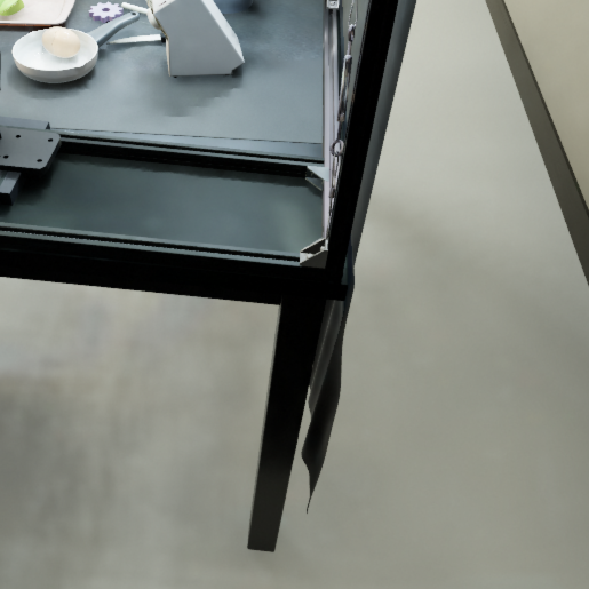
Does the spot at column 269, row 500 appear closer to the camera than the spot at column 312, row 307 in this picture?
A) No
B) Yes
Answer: A
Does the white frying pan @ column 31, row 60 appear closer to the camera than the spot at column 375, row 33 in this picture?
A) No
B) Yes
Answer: A
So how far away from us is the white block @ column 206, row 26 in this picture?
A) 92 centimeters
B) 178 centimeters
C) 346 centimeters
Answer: A
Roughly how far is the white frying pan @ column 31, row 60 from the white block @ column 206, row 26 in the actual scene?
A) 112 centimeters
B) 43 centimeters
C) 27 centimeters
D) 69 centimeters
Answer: C
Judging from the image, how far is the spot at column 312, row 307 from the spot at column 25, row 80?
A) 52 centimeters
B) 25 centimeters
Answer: A
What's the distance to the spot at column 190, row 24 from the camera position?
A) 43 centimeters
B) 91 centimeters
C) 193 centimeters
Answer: B
